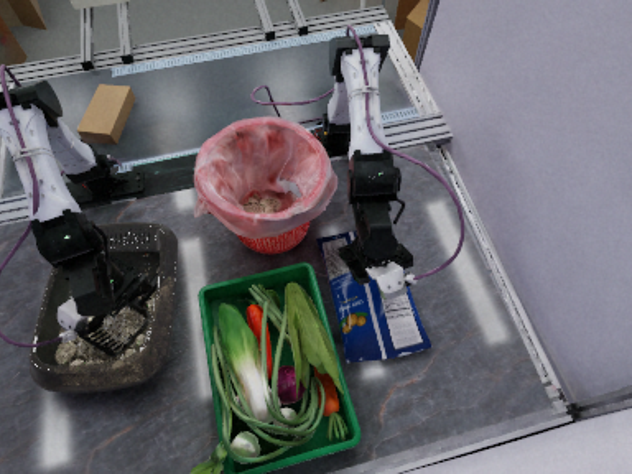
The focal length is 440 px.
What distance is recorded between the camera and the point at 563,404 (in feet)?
2.916

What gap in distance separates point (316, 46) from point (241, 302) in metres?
0.881

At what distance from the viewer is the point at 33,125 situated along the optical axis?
68.3 cm

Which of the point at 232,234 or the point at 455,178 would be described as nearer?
the point at 232,234

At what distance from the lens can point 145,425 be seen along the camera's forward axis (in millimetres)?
851

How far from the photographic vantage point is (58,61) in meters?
1.366

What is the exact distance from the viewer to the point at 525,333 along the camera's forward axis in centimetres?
99.6

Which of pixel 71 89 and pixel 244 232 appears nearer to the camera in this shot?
pixel 244 232

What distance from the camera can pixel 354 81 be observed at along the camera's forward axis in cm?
73.7

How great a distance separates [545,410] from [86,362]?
35.99 inches

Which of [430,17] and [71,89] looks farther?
[71,89]

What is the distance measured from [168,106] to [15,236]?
1.711 feet

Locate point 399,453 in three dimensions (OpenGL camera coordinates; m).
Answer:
(0.157, -0.408, -0.837)

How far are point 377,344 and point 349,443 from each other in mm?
203

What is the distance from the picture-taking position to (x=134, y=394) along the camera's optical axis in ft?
2.885

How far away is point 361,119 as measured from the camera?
73.2cm

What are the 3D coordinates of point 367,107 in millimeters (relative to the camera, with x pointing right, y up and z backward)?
(84, 210, -723)
